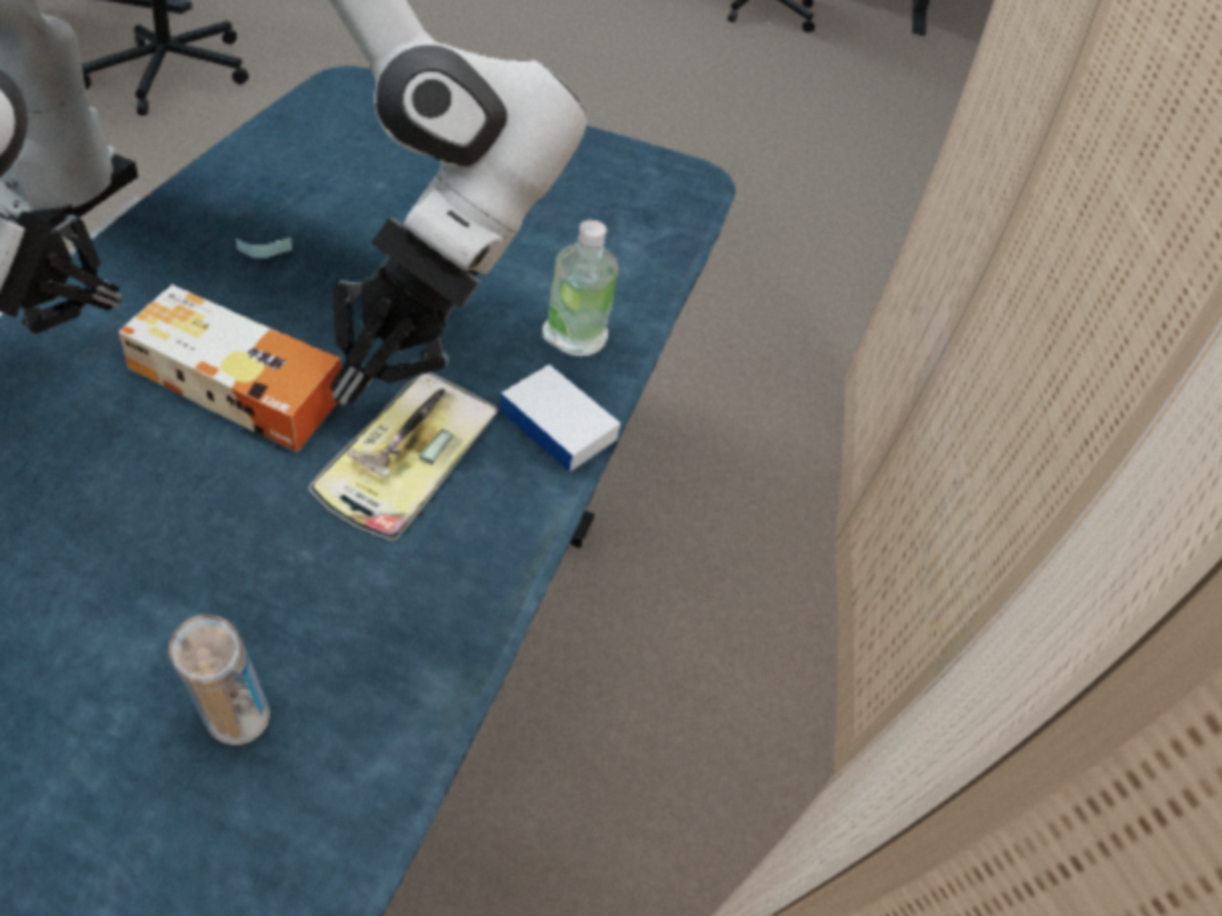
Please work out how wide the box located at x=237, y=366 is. 100 millimetres
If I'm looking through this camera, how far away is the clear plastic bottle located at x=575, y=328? 919 millimetres
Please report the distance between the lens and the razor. 792 millimetres
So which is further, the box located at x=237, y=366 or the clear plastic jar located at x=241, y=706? the box
